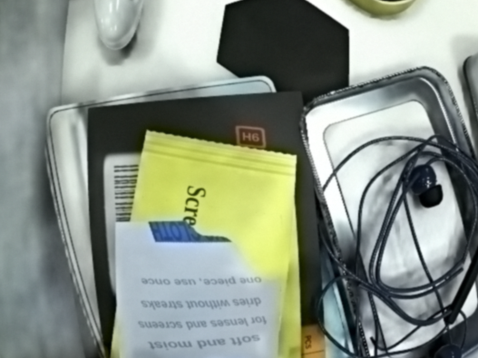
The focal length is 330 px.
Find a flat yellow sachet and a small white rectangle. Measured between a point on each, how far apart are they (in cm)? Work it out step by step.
Flat yellow sachet: pixel (249, 196), depth ≈ 12.0 cm
Small white rectangle: pixel (223, 343), depth ≈ 10.5 cm
Gap in the image plane ≈ 5.4 cm
Depth gap = 12.0 - 10.5 = 1.5 cm
Distance = √(gap in the image plane² + depth gap²) = √(5.4² + 1.5²) = 5.6 cm
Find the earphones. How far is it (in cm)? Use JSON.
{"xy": [444, 357], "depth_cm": 11.0}
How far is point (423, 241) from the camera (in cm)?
13.2
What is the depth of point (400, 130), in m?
0.141
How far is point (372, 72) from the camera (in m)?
0.150
